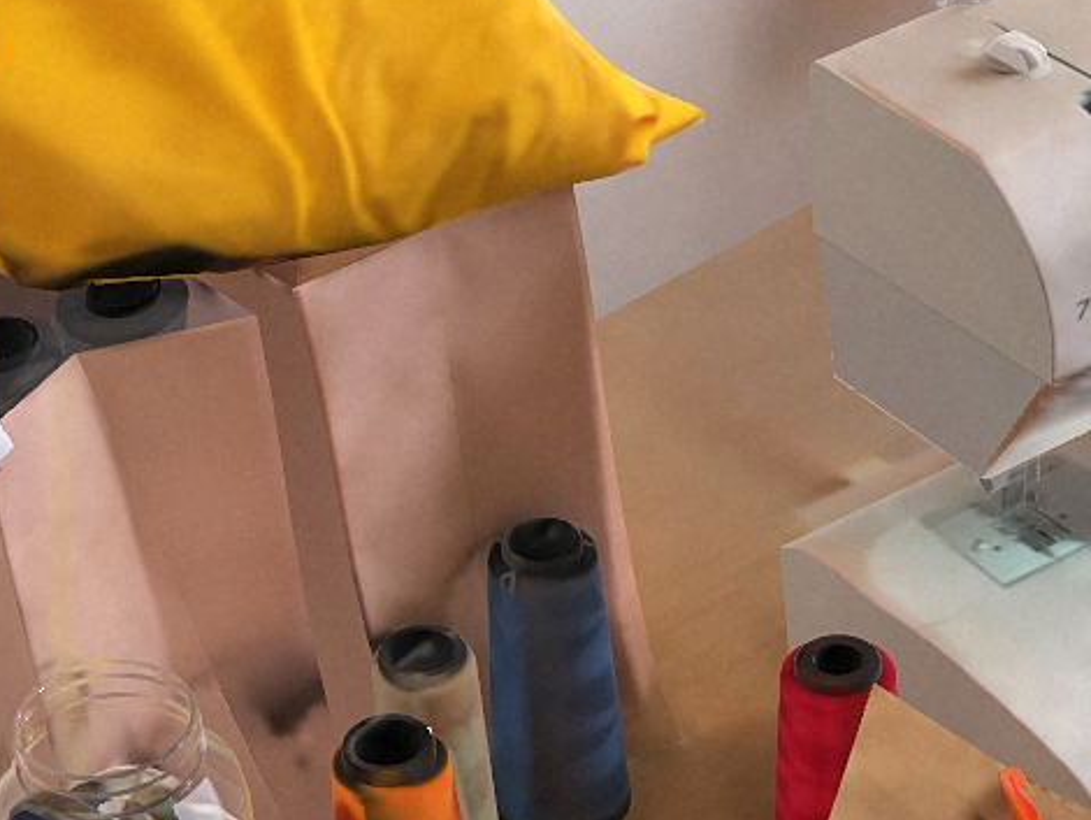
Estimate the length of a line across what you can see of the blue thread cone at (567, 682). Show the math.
Actual size ≈ 4.8 cm
Endpoints: (490, 694), (615, 676)
Apparent size = √((615 − 490)² + (694 − 676)²) = 126 px
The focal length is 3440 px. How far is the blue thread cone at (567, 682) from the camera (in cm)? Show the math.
Depth = focal length × actual size / apparent size = 3440 × 4.8 / 126 = 131.0 cm
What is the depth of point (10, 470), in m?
1.164
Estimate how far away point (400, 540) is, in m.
1.274
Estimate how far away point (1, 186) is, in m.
1.213
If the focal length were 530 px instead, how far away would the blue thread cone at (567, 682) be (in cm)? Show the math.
Depth = focal length × actual size / apparent size = 530 × 4.8 / 126 = 20.2 cm
